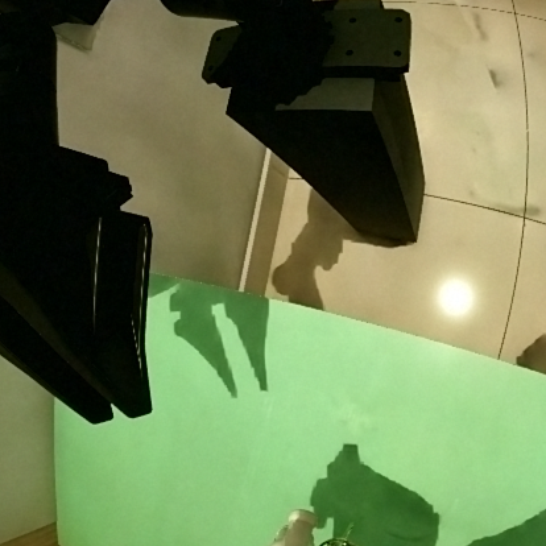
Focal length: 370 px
### How far is the point at 516,445 from where the picture was taken?
[A] 0.198 metres
[B] 0.109 metres
A

### Say the depth of the point at 106,355.
[A] 0.173 metres
[B] 0.123 metres
B

### Estimate the depth separation of the point at 364,136 relative to the point at 351,500.
[A] 0.042 metres
[B] 0.170 metres
[C] 0.085 metres
[D] 0.021 metres
C

### which is deeper the point at 128,267 or the point at 238,327
[A] the point at 238,327
[B] the point at 128,267
A

### Give the depth of the point at 222,451 relative to the camera.
[A] 0.298 metres
[B] 0.184 metres
A

